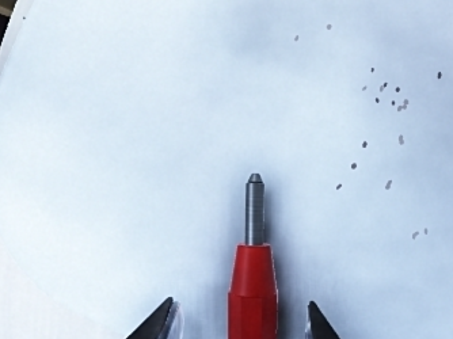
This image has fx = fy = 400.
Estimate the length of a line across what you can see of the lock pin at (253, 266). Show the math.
Actual size ≈ 1.1 cm
Edges: (233, 266), (273, 266)
Apparent size = 273 - 233 = 40 px
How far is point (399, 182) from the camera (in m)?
0.109
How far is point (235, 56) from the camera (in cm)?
10.8
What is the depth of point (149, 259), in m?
0.110
